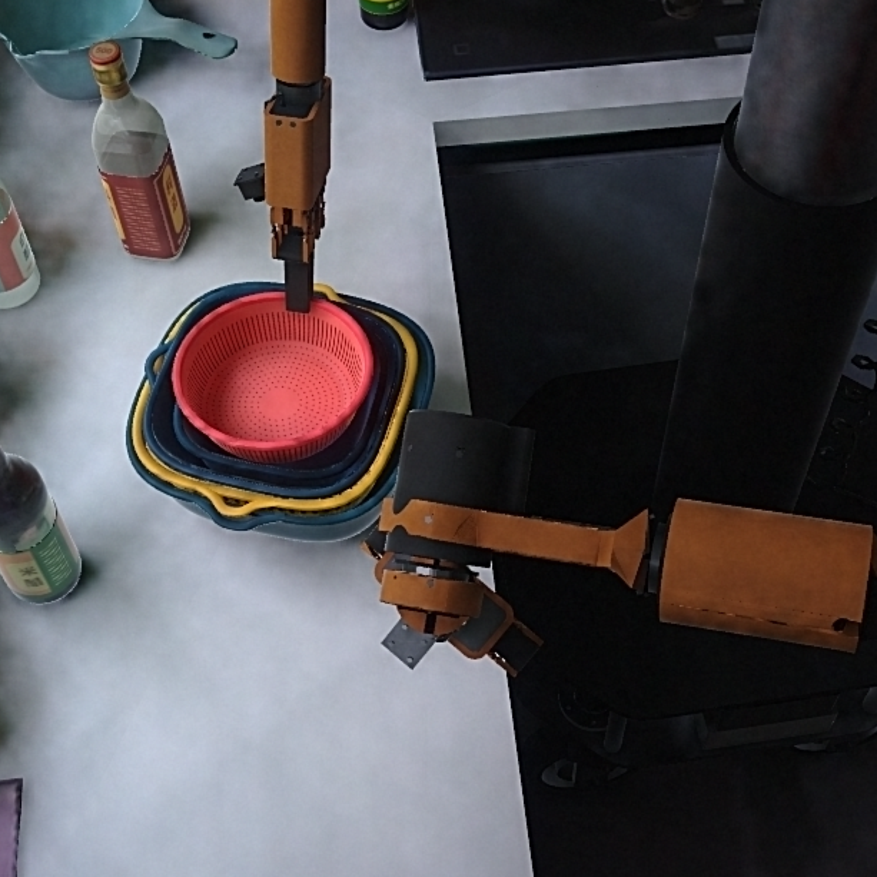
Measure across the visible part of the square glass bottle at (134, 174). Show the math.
Physical span ~ 7.3 cm
Endpoints: (103, 183), (174, 163)
Span in the image = sqrt((174 - 103)**2 + (183 - 163)**2) = 74 px
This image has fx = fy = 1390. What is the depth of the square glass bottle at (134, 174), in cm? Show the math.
Distance = focal length * physical span / span in the image = 1390 * 7.3 / 74 = 137.1 cm
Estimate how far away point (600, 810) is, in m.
1.842
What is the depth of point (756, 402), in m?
1.311
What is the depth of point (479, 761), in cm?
114.7
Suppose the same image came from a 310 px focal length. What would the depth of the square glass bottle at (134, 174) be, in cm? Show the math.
Distance = focal length * physical span / span in the image = 310 * 7.3 / 74 = 30.6 cm
